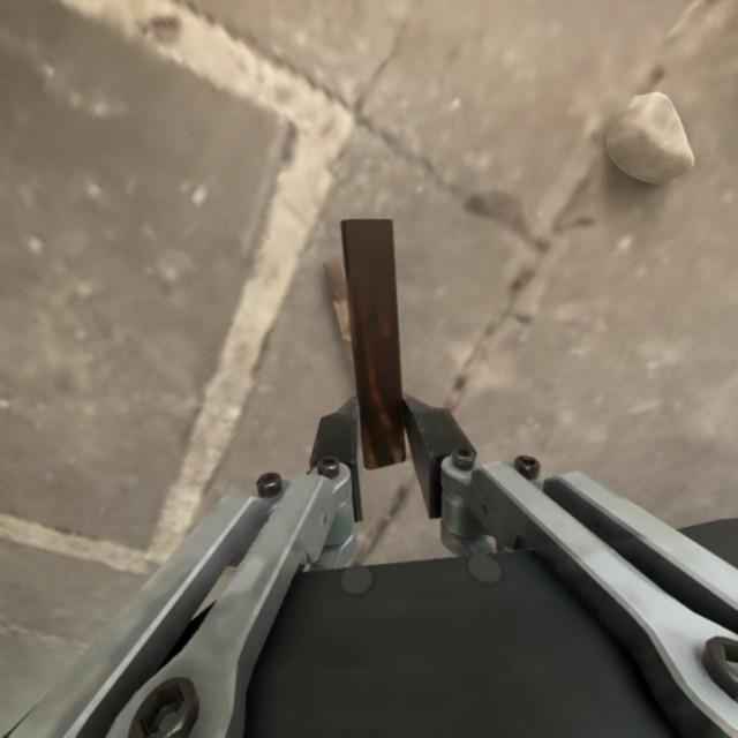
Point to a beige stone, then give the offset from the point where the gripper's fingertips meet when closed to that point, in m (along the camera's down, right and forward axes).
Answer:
(660,144), offset (-0.131, 0.147, 0.020)

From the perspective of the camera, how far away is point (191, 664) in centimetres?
3.1

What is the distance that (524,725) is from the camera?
3.0 centimetres

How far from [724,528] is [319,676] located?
27.8 centimetres

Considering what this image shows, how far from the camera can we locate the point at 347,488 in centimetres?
7.0

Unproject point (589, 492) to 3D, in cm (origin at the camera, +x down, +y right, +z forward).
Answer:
(2.1, 3.7, 5.1)

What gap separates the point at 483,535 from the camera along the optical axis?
0.072m

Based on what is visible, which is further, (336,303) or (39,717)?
(336,303)

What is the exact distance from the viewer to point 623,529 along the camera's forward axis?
0.045m

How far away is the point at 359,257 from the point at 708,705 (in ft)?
0.375

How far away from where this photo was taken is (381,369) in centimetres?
12.3

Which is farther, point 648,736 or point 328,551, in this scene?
point 328,551

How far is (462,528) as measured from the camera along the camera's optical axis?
7.1 centimetres

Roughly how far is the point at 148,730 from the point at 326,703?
0.66 inches

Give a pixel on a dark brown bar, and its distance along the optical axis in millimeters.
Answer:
(378, 295), 116 millimeters

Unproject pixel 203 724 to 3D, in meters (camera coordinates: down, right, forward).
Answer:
(0.032, -0.015, 0.027)

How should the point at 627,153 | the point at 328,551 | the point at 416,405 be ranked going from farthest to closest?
the point at 627,153 → the point at 416,405 → the point at 328,551

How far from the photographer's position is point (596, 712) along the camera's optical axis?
0.100 ft
